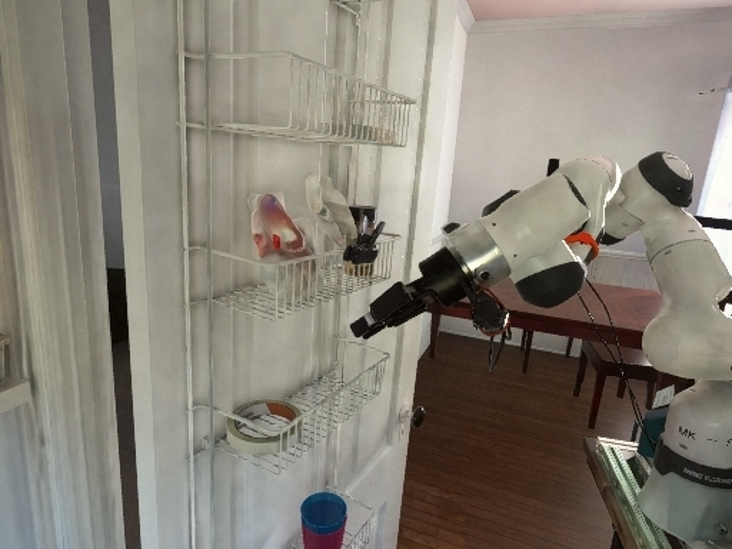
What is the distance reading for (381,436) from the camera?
1069mm

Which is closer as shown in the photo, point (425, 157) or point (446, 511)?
point (425, 157)

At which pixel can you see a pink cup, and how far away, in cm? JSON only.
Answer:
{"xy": [336, 541], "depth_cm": 71.7}

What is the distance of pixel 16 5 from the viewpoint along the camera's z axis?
34.2 cm

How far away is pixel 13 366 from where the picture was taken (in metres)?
0.40

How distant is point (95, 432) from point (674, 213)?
1004 mm

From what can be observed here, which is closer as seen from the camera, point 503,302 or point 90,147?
point 90,147

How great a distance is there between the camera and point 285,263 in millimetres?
442

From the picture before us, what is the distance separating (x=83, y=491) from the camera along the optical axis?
46.8 centimetres

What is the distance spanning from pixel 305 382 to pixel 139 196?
0.42m

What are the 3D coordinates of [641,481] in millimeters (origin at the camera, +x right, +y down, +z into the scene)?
(607, 455, 973)

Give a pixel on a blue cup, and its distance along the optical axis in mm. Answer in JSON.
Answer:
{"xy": [326, 509], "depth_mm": 774}

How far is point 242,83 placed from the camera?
20.39 inches

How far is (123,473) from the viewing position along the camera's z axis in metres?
2.01

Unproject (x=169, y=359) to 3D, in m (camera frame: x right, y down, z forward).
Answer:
(-0.219, 0.095, 0.491)

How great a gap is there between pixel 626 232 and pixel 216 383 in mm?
839

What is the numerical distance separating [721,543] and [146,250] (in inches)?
39.36

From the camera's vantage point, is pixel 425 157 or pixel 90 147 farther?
pixel 425 157

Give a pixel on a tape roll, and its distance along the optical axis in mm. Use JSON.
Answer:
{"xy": [260, 449], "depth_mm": 543}

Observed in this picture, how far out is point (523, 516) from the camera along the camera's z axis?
191.6 cm
